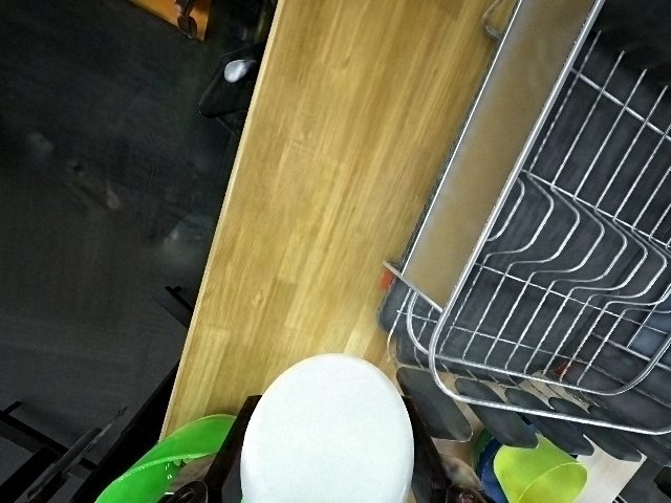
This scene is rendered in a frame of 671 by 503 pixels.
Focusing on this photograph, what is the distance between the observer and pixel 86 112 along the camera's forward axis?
2.457 ft

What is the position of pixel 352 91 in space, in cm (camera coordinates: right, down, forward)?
(1.6, -15.1, 19.2)

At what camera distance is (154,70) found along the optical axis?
0.75m

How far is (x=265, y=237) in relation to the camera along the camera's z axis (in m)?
0.21

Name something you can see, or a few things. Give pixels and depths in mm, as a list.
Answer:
- grey dish rack [515,130]: 113 mm

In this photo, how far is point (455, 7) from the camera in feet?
0.62

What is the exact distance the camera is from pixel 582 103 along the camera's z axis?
18.8 cm

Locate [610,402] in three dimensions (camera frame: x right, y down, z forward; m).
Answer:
(0.338, 0.186, 0.251)

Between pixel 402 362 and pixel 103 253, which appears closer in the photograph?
pixel 402 362

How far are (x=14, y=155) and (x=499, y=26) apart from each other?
1.45m

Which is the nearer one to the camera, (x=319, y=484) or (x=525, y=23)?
(x=319, y=484)

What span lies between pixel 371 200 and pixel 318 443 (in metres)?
0.20

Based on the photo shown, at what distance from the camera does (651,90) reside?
193 millimetres

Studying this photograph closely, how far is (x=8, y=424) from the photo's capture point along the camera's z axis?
0.88 meters

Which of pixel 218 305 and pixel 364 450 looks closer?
pixel 364 450

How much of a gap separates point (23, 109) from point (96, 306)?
76.7 cm

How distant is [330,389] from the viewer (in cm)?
9.1

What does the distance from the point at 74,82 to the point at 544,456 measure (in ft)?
5.14
